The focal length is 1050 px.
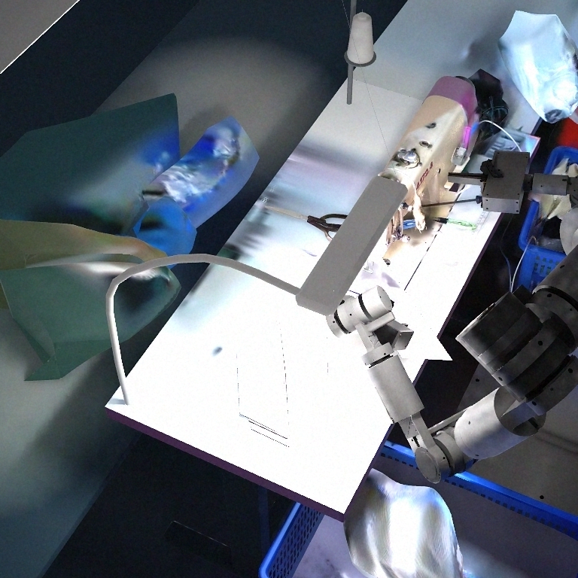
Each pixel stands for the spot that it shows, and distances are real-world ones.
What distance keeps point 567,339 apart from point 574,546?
0.708 meters

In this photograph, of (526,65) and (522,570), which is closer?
(522,570)

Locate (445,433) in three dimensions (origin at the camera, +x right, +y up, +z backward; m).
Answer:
(0.296, -0.273, -1.988)

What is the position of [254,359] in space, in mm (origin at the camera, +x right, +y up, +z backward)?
(-75, -151, -2248)

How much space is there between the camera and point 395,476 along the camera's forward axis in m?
2.305

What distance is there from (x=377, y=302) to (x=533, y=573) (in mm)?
737

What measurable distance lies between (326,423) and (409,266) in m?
0.472

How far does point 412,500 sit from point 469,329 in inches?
27.74

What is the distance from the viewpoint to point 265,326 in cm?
230.5

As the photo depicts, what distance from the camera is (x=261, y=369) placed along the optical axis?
2.231m

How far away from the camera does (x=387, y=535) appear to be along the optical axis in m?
2.290

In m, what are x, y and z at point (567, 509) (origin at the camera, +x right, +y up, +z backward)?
(0.633, -0.502, -2.380)

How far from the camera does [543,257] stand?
8.761 feet

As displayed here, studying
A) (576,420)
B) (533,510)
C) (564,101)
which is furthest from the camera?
(564,101)

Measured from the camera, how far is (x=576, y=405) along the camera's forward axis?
237.7 cm

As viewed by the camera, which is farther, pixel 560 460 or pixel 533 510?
pixel 560 460

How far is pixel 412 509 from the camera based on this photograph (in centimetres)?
227.5

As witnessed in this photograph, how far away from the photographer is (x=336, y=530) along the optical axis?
2330 millimetres

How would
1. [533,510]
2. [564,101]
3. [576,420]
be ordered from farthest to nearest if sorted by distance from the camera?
[564,101], [576,420], [533,510]

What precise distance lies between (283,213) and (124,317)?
0.454 metres

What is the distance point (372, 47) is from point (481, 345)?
1.136 metres

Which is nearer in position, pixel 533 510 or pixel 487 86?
pixel 533 510

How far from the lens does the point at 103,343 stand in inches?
96.59
